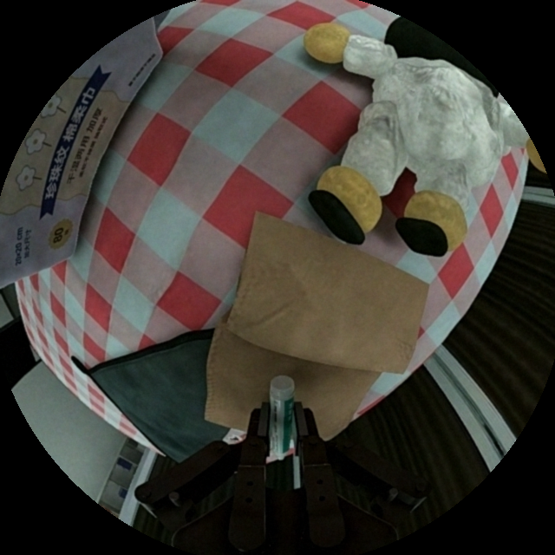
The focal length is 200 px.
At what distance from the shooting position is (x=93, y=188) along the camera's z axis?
10.4 cm

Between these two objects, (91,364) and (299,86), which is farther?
(91,364)

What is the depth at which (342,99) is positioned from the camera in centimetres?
8.8

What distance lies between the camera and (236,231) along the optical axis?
120 mm

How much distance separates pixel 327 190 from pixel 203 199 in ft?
0.247

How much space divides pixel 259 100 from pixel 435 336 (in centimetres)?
24.9

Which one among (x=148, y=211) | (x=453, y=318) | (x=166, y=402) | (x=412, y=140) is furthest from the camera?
(x=166, y=402)

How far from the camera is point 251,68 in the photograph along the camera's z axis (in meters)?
0.078

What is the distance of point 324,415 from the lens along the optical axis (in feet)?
0.524

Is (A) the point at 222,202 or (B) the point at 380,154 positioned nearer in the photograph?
(B) the point at 380,154

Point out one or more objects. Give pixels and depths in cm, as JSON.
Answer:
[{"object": "plush doll", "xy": [415, 132], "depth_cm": 5.5}, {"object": "brown paper bag", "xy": [310, 327], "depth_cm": 12.6}, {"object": "marker pen", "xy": [285, 401], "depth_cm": 10.5}]

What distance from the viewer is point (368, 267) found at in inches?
4.92

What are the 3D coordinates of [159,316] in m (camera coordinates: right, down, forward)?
(-0.097, 0.033, 0.142)

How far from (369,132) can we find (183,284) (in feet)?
0.480

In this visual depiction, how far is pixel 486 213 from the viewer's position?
0.349 feet

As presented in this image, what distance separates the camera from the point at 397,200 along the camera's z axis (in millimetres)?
110

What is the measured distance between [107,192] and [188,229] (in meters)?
0.084

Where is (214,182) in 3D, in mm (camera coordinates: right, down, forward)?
(-39, -58, 109)
